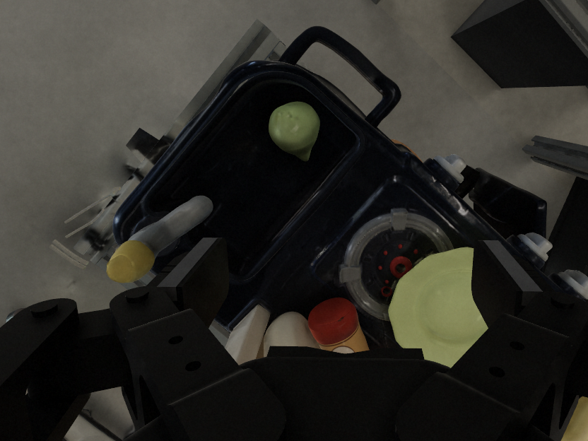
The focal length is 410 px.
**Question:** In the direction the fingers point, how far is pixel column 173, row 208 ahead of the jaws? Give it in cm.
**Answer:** 13.9 centimeters.

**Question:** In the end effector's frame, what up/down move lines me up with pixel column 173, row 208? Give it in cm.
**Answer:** Down by 2.7 centimeters.

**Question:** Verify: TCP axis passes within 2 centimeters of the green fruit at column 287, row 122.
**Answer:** Nope.

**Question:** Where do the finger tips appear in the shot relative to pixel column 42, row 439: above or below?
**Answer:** Above.

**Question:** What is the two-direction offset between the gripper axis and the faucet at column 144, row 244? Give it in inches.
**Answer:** Left by 5.0 inches; down by 1.4 inches.

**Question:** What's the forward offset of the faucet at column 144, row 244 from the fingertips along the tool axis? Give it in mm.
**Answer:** 94 millimeters.

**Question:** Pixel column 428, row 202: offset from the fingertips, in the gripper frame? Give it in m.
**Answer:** Right by 0.054 meters; down by 0.023 meters; forward by 0.142 meters.

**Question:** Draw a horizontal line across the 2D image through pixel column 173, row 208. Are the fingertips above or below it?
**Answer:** Below.

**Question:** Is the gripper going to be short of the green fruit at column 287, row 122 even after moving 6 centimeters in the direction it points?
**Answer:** Yep.

